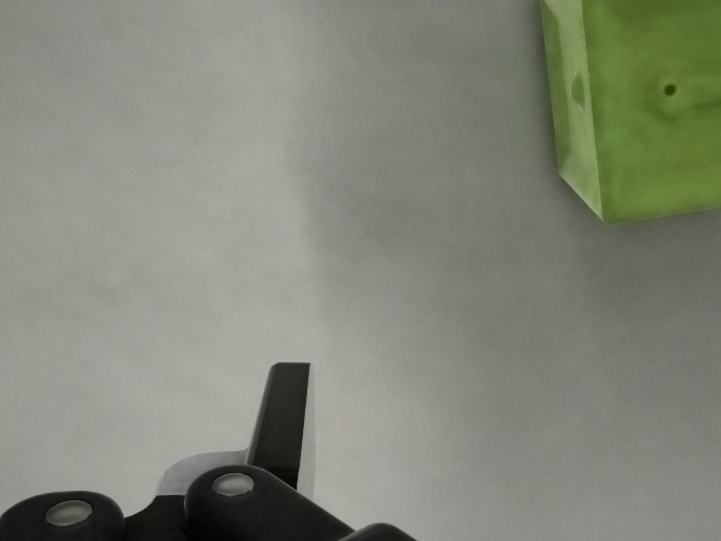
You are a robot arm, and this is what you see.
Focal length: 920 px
i need the depth for the light green cube @ x=651, y=73
Roughly is fine. It's roughly 20 cm from the lens.
depth from camera for point x=167, y=147
Roughly is fine. Point x=167, y=147 sits about 26 cm away.
the depth at point x=77, y=291? Roughly is fine. It's 28 cm away.
What distance separates point x=567, y=392 from the camera? Roughly is fine. 29 cm from the camera.
Find the depth of point x=355, y=108. Roughly is fine. Looks like 26 cm.
